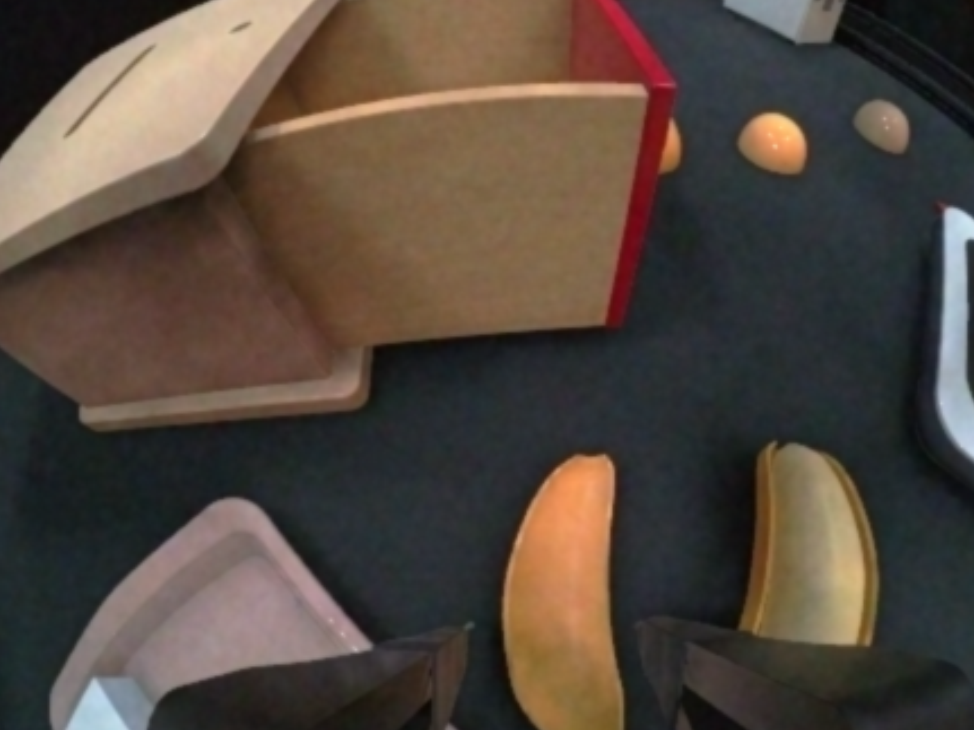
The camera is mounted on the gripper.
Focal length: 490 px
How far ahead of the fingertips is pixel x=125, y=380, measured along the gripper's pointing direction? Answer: 30 millimetres
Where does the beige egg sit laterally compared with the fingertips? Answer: right by 228 millimetres
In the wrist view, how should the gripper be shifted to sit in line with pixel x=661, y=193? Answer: right by 53 millimetres, then up by 145 millimetres
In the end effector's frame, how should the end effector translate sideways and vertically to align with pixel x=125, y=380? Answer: left by 157 millimetres, then up by 62 millimetres
